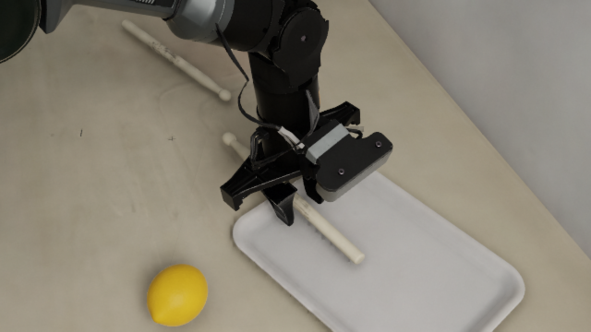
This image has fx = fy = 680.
[request] For the yellow citrus fruit, is its width over 4 cm? (yes/no)
[reply] yes
[request] Depth estimate for the yellow citrus fruit, please.
[reply] Along the camera's viewing axis, the yellow citrus fruit is 59.9 cm out.
